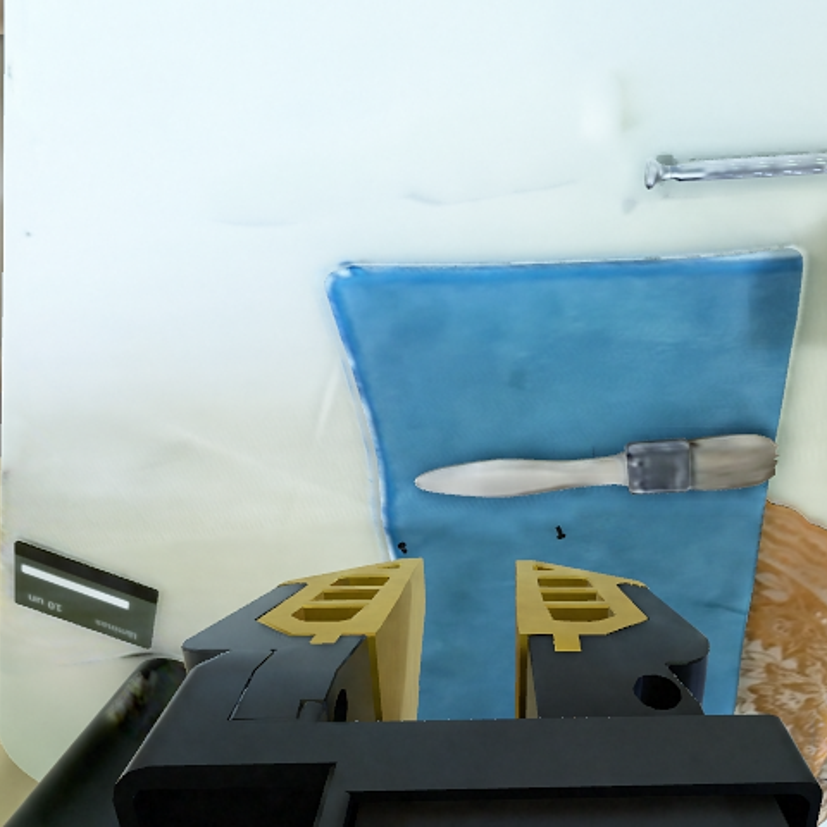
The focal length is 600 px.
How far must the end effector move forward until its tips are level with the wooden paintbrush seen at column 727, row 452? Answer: about 11.1 centimeters
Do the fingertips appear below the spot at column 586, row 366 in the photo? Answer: yes
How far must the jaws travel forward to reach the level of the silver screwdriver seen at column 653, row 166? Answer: about 10.5 centimeters
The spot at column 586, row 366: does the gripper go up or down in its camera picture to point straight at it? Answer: up
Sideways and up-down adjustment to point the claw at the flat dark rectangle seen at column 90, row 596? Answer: left 23.8 centimeters; down 12.5 centimeters
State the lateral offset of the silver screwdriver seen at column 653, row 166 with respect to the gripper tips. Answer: right 6.4 centimeters
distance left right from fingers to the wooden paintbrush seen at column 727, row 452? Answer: right 10.6 centimeters
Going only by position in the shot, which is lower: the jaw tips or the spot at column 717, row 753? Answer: the spot at column 717, row 753
